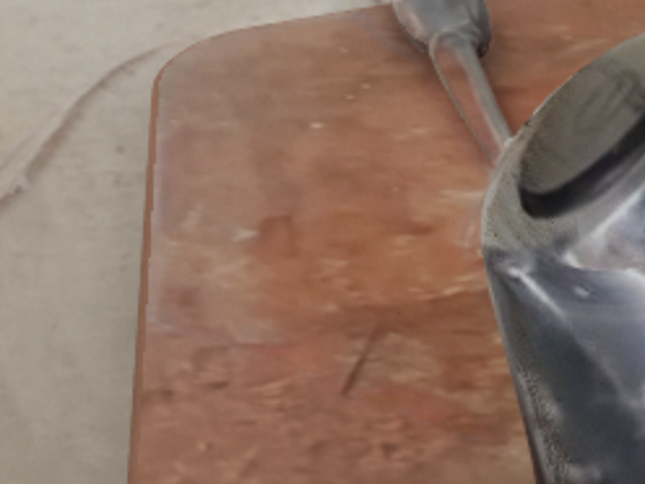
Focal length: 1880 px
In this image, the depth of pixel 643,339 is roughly two hundred sixty-one millimetres.
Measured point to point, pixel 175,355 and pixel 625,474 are two hundred sixty-eight millimetres apart.
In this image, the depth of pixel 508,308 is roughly two hundred sixty-three millimetres.
